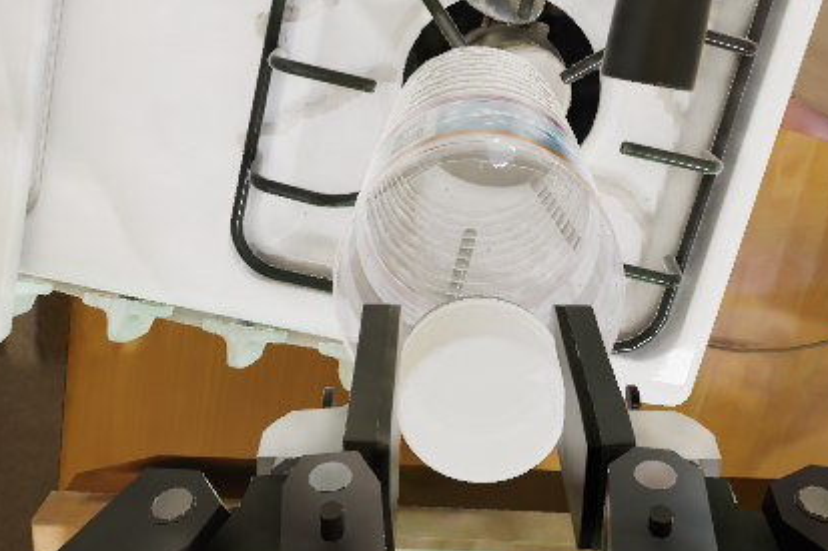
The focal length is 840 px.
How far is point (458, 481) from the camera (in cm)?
63.2
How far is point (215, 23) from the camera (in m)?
0.402
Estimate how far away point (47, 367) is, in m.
1.468
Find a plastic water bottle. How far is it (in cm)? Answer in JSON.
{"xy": [458, 219], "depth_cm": 15.7}
